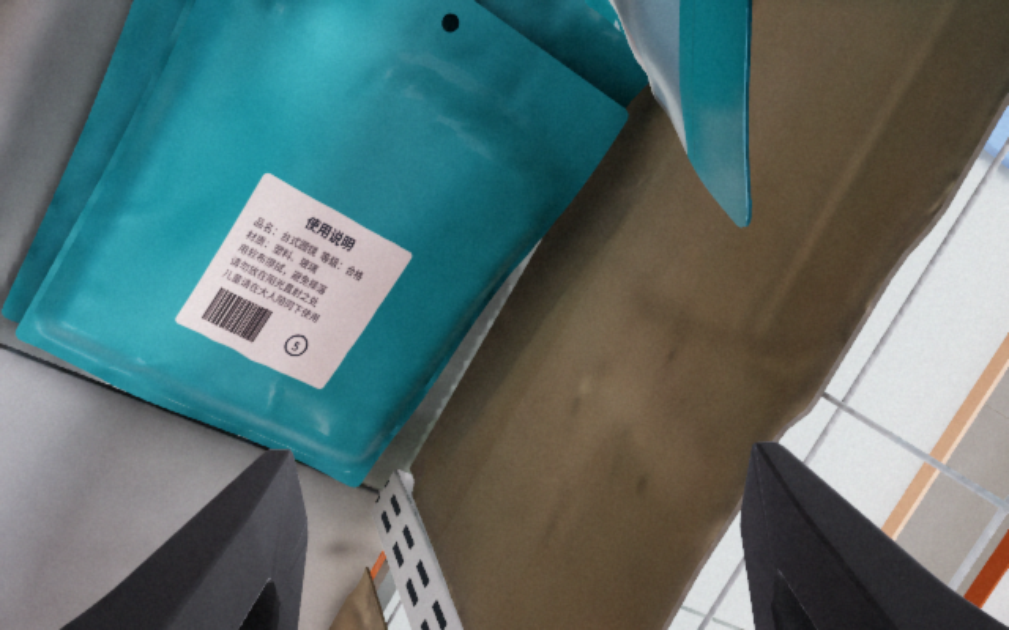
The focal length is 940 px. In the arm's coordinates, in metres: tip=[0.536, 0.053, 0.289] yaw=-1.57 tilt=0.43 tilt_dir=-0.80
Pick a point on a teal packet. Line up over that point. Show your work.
Teal packet: pixel (714, 82)
Going straight down, the gripper lands at: (292, 147)
Error right in the picture: about 0.038 m
Error up in the picture: about 0.043 m
Picture right, in the arm's axes = (cos(yaw), sin(yaw)) = (cos(-1.57), sin(-1.57)) = (0.001, -1.000)
Picture up, in the arm's axes = (-sin(yaw), cos(yaw)) = (1.000, 0.001)
Move = error right * picture right + error up * picture up = 0.038 * (0.001, -1.000) + 0.043 * (1.000, 0.001) = (0.043, -0.038) m
Goal = tip + move = (0.536, 0.053) + (0.043, -0.038) = (0.579, 0.015) m
Distance to move = sqrt(0.043^2 + (-0.038)^2) = 0.057 m
Lined up before moving (within 0.02 m)? 0.057 >= 0.02, so no
